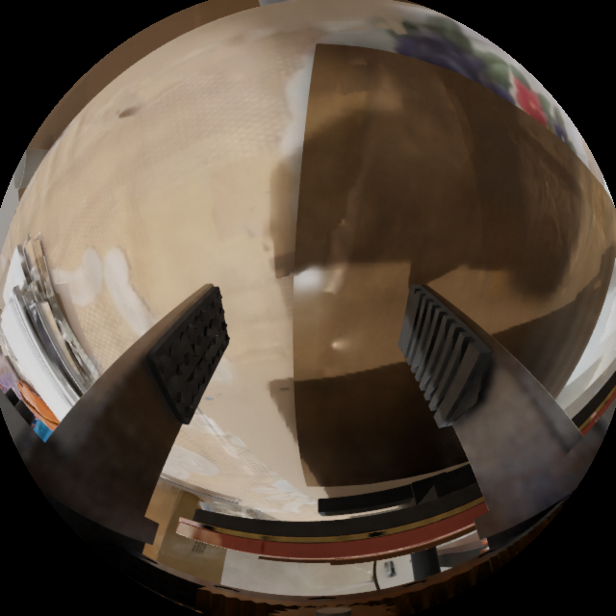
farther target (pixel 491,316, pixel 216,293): pixel 491,316
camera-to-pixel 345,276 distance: 96 mm
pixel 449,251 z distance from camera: 96 mm
